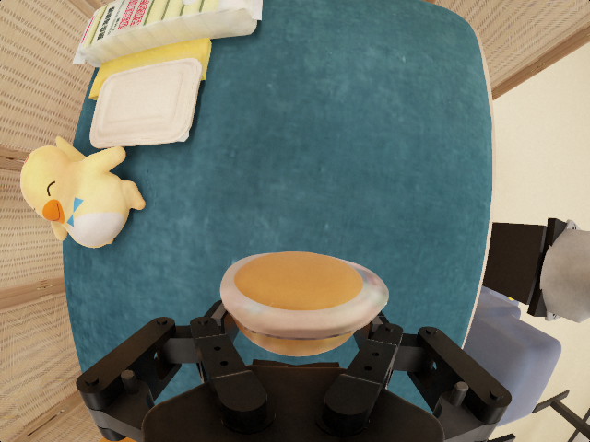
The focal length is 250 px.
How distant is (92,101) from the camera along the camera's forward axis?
0.318 m

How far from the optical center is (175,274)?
1.037 feet

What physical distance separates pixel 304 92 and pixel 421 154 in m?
0.171

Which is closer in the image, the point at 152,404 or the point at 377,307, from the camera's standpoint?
the point at 152,404

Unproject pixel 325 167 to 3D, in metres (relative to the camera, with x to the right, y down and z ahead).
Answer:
(0.037, -0.065, 0.300)

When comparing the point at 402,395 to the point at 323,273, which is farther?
the point at 402,395

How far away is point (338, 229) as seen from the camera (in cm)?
30.2

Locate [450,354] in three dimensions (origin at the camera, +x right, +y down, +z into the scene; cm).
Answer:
(6.0, 5.1, 7.5)

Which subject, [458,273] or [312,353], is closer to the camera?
[312,353]

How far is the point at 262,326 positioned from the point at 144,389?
0.050 metres

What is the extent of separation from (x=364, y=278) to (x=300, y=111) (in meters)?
0.241

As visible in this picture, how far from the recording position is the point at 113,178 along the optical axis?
0.270m

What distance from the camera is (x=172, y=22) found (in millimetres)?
242

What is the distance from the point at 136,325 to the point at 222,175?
27.4cm

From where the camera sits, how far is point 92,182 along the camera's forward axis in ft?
0.770

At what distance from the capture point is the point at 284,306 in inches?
3.95

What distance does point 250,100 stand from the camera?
0.994 ft
